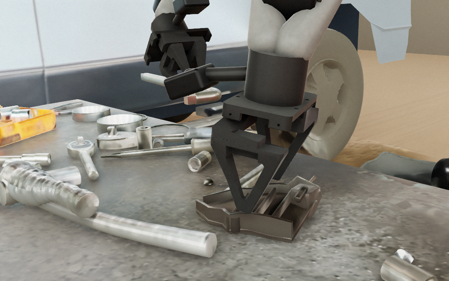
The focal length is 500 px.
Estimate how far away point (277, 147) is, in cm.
43.7
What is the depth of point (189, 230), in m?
0.462
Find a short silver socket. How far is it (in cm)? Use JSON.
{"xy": [204, 155], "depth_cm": 68.8}
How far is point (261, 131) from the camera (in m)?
0.546
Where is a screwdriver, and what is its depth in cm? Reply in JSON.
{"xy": [204, 144], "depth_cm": 73.3}
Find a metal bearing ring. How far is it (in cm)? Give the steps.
Pixel: (89, 111)
Edge pixels: (71, 115), (110, 112)
Size in pixels = √((110 - 71)² + (115 - 112)²) = 39 px
True size ≈ 7.4 cm
Distance from the camera = focal length · true size / size in pixels = 500 · 7.4 / 39 = 94.9 cm
